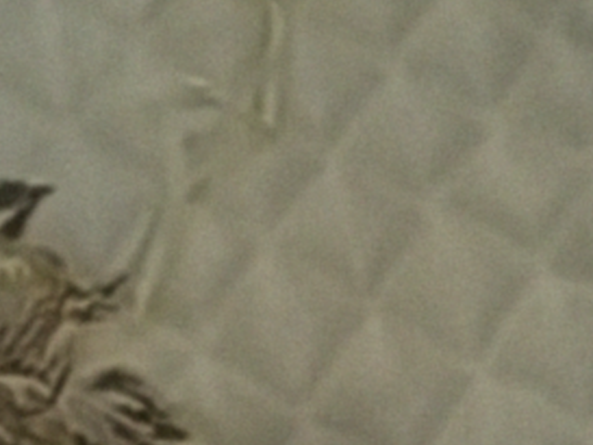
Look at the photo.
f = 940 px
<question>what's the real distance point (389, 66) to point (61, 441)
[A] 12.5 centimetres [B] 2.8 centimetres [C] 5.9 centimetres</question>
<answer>A</answer>
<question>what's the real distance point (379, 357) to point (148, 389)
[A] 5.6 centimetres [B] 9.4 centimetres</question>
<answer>A</answer>
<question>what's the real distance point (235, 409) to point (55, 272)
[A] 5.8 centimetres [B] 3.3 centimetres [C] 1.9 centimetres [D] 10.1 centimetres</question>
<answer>A</answer>
